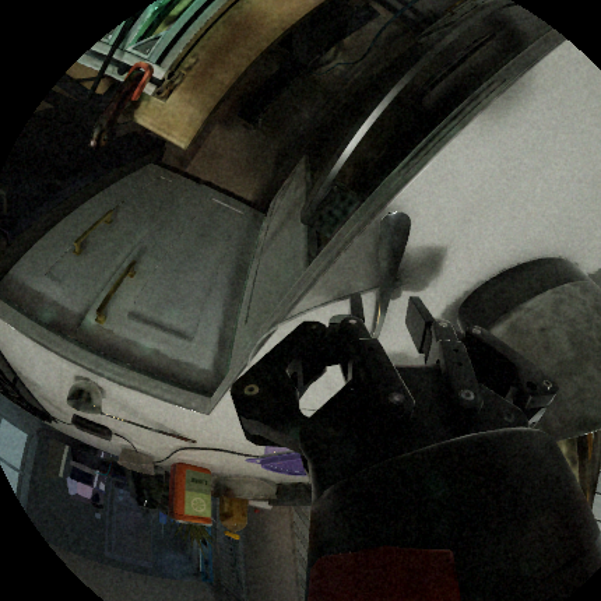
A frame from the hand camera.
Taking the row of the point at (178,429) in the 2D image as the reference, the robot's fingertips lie above it.
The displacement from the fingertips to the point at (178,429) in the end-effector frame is 33.1 centimeters left, 29.3 centimeters down and 7.6 centimeters forward.
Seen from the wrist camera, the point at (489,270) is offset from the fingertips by 9.6 centimeters right.
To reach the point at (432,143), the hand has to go right.
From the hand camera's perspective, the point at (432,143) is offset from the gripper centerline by 11.1 centimeters up.
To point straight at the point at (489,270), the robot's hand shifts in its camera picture up.
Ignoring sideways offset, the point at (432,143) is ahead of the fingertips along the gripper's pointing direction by 0.5 centimeters.
